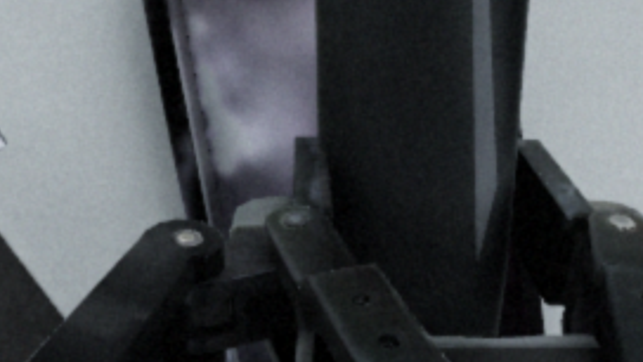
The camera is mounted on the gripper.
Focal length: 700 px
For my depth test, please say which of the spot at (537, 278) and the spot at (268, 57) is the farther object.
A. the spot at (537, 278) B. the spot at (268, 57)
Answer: B. the spot at (268, 57)
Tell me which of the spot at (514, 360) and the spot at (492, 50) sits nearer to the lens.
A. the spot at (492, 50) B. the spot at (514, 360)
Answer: B. the spot at (514, 360)
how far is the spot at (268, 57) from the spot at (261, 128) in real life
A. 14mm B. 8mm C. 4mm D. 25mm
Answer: D. 25mm
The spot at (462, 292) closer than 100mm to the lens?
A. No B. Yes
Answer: A. No
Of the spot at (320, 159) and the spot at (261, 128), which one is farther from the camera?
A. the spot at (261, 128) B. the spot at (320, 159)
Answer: A. the spot at (261, 128)
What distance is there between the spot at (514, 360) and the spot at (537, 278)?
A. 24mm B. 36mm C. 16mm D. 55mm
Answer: D. 55mm
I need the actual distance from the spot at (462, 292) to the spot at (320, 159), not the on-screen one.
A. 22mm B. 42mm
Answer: B. 42mm
